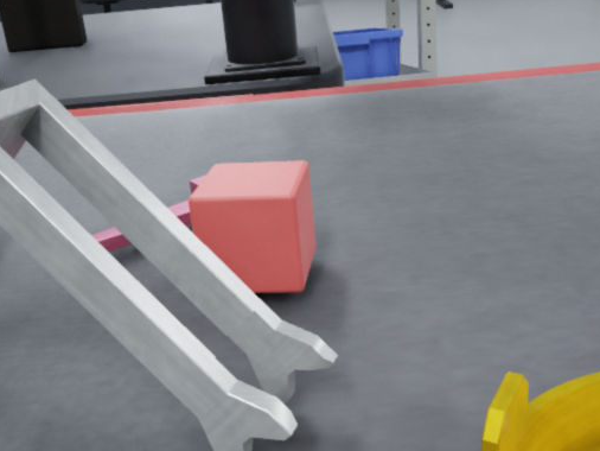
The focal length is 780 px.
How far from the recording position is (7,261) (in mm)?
319

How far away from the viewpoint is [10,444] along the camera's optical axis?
8.20 inches

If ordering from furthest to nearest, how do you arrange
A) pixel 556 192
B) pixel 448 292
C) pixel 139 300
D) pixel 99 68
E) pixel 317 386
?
pixel 99 68
pixel 556 192
pixel 448 292
pixel 317 386
pixel 139 300

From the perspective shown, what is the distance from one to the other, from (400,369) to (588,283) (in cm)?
8.0

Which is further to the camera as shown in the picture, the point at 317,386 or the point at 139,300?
the point at 317,386

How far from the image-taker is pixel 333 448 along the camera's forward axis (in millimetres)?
194

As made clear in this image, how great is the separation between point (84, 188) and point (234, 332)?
5.3 centimetres

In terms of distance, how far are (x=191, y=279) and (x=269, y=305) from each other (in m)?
0.071

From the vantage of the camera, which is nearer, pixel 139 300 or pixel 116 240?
pixel 139 300

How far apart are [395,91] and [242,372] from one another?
1.086ft

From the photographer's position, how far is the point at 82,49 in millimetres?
1004

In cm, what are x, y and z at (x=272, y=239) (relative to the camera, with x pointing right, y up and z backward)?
(-0.9, -0.4, -25.4)

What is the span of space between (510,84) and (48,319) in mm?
353

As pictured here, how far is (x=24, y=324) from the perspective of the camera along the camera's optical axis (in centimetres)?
26.9

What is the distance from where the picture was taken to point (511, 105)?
1.522ft

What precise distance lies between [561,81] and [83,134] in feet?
1.287

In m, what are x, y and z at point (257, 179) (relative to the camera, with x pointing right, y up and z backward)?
(-0.014, 0.015, -0.263)

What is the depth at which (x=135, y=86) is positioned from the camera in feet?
2.519

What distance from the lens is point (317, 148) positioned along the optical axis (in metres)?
0.420

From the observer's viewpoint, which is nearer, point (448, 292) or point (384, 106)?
point (448, 292)

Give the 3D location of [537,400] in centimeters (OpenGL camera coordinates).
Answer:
(4.8, -3.6, -15.9)

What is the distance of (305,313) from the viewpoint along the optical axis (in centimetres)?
25.8

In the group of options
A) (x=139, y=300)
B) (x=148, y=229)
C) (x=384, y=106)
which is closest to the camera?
(x=139, y=300)
